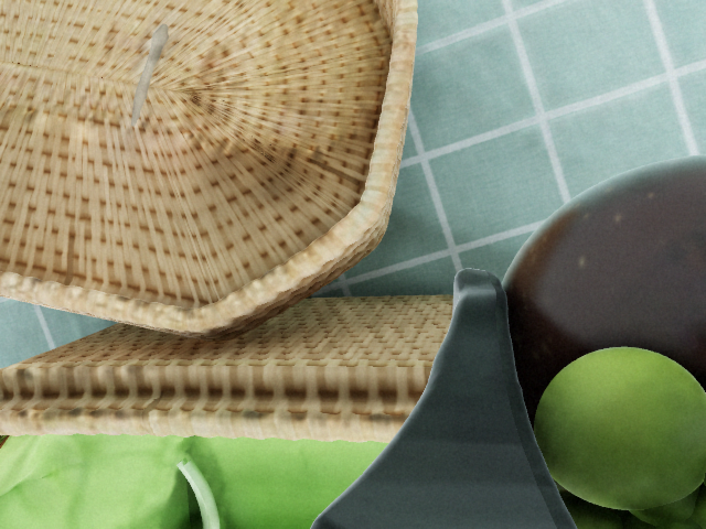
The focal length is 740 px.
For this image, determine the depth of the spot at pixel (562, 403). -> 9.1 centimetres
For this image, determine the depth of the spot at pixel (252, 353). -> 21.4 centimetres
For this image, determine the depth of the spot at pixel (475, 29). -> 28.0 centimetres
